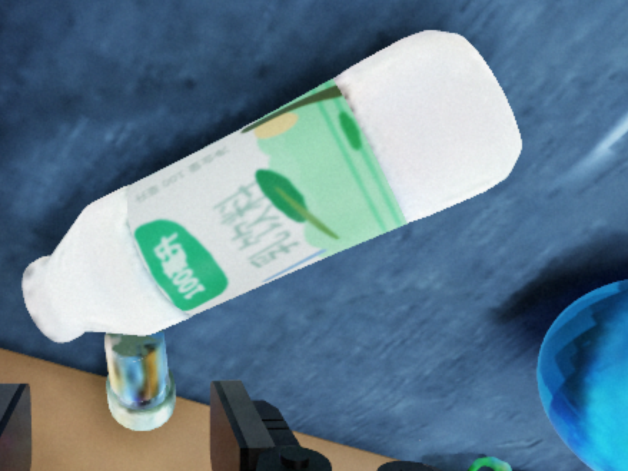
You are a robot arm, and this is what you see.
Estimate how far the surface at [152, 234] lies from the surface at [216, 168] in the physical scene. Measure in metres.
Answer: 0.021 m
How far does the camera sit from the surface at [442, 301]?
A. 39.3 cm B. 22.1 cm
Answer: B
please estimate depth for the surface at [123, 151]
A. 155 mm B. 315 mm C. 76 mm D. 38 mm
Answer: A
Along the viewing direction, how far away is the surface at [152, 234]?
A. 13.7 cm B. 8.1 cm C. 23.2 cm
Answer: A
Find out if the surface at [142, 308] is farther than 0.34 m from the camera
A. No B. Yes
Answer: A
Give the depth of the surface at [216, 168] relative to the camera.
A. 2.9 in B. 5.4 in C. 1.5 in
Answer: B
